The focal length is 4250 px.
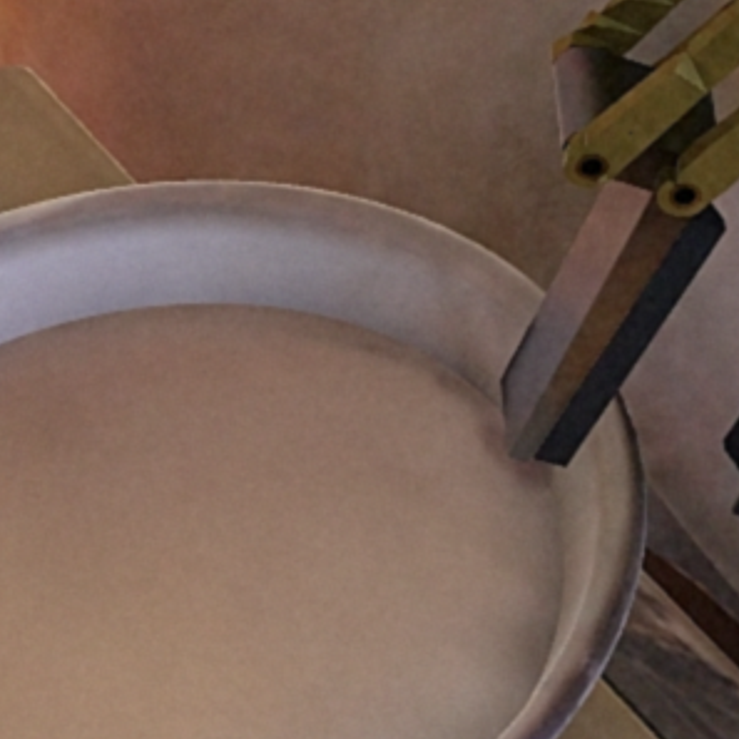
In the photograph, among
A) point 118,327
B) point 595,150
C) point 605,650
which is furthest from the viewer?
point 118,327

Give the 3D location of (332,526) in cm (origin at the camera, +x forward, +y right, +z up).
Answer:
(85.9, -0.8, -3.2)

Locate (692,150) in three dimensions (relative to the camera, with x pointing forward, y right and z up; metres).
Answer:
(0.749, 0.057, 0.039)

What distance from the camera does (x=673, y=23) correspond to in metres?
1.188

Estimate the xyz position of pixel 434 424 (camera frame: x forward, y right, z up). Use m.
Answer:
(0.875, 0.013, -0.011)

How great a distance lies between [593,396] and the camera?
79.7 centimetres

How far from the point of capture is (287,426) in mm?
880

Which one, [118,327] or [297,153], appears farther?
[297,153]

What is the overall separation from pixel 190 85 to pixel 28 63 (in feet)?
0.218

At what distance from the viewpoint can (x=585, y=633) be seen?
0.803 m

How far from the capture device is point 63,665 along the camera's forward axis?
0.842m

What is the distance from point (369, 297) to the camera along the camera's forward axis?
896 mm

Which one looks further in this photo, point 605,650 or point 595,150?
point 605,650

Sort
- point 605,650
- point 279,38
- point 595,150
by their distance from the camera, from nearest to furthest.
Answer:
point 595,150 < point 605,650 < point 279,38

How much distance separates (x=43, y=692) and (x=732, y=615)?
28.2 centimetres

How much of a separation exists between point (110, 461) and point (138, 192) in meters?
0.063

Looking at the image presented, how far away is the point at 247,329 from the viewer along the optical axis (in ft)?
2.960

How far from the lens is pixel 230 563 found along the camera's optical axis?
0.855 metres

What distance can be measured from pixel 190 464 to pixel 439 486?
0.174ft

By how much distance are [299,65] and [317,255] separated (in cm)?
29.1

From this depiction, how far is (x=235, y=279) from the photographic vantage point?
0.907 meters

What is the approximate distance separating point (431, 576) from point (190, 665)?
5.1 cm
